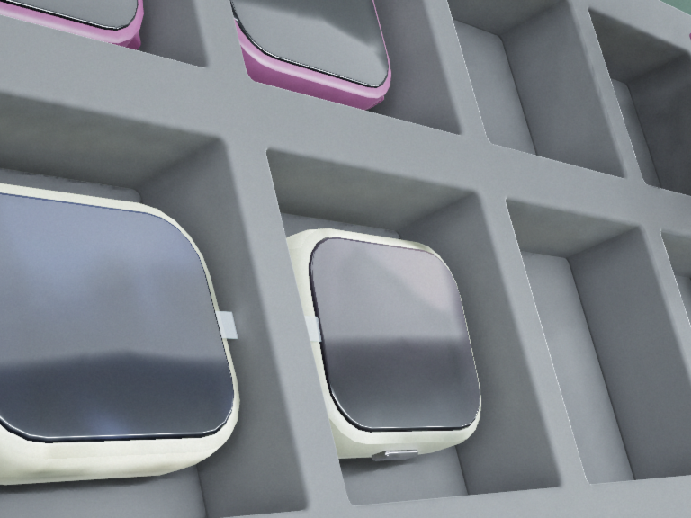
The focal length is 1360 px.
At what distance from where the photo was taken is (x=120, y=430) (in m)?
0.186

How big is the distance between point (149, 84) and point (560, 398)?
10.6 cm

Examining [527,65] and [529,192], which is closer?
[529,192]

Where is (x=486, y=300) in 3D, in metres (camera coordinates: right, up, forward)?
(0.028, -0.008, 0.268)

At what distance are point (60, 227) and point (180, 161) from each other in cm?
3.4

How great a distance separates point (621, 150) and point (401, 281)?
0.343 ft

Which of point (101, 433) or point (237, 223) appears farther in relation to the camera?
point (237, 223)

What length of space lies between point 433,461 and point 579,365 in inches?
2.80

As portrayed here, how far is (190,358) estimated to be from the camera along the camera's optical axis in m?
0.201

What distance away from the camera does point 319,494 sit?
0.660 feet

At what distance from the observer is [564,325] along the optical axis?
0.323 m

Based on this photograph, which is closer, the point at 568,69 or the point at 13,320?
the point at 13,320

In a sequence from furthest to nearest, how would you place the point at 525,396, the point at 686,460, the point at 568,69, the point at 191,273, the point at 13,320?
1. the point at 568,69
2. the point at 686,460
3. the point at 525,396
4. the point at 191,273
5. the point at 13,320

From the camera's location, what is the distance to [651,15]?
0.382 metres

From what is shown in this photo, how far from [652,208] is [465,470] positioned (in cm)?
9.9

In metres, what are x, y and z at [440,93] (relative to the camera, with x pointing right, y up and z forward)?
(0.020, 0.034, 0.280)

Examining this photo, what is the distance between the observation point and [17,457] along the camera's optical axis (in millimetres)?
174

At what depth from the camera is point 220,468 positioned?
0.211m

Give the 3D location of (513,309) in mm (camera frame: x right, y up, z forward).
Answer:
(33, -10, 264)

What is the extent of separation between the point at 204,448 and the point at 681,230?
0.180 metres

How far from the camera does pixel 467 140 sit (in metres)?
0.275

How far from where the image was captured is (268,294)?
0.210 metres

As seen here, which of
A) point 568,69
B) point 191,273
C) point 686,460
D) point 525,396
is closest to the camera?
point 191,273
